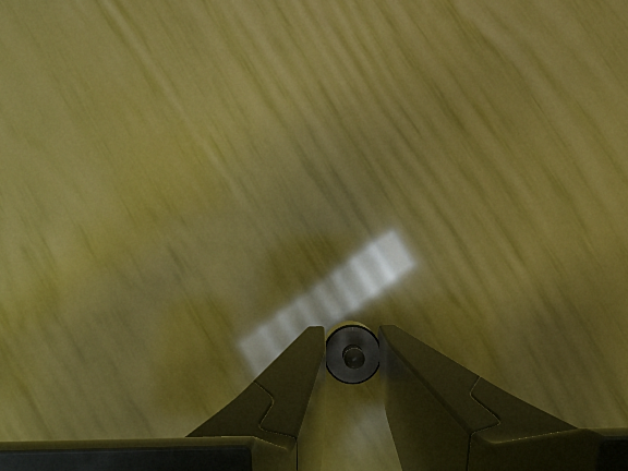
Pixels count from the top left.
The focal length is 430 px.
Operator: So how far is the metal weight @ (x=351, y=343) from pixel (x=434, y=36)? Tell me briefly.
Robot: Approximately 10.8 centimetres.
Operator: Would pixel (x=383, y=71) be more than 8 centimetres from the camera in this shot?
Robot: Yes
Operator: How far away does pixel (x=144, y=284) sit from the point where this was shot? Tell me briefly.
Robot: Close to 14.0 centimetres.
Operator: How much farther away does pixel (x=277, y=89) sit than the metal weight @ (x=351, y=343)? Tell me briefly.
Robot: Roughly 4.0 centimetres farther from the camera.
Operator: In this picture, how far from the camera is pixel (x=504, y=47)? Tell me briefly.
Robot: Estimated at 14.7 centimetres.
